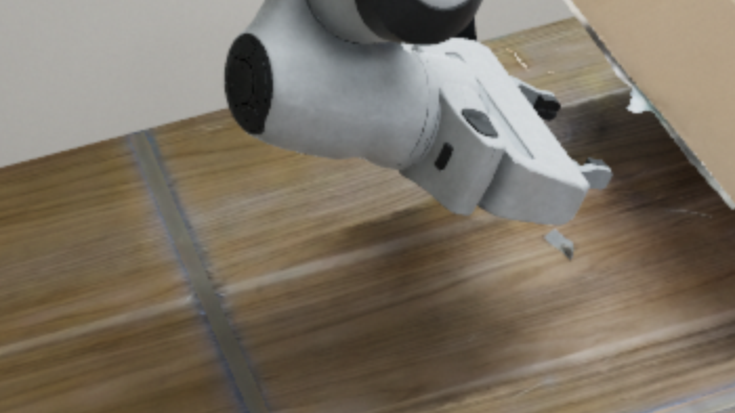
Operator: So how much further back is the spot at 551,53 than the spot at 303,1, then? Answer in a sentence.
Robot: The front-to-back separation from the spot at 303,1 back to the spot at 551,53 is 0.37 meters.
Operator: how far between the spot at 494,158 and the spot at 341,24
Answer in a sentence.
Robot: The vector from the spot at 494,158 to the spot at 341,24 has a length of 0.15 meters.
Operator: Depth estimate for the spot at 513,162, please. Answer in a sentence.
Robot: In camera coordinates, the spot at 513,162 has a depth of 2.19 meters.
Operator: Checking: how far is the spot at 513,162 from the spot at 89,233? Answer in a sentence.
Robot: Measured point to point, the spot at 513,162 and the spot at 89,233 are 0.41 meters apart.
Operator: Could you estimate how far the spot at 494,158 is from the camera? Answer in a sentence.
Robot: In camera coordinates, the spot at 494,158 has a depth of 2.19 meters.
Operator: how far between the spot at 635,382 and the spot at 303,1
Answer in a sentence.
Robot: The real-world distance between the spot at 635,382 and the spot at 303,1 is approximately 0.37 meters.
Operator: Could you estimate how far the spot at 635,382 is from the camera? Answer in a sentence.
Robot: From where the picture was taken, the spot at 635,382 is about 2.25 meters away.
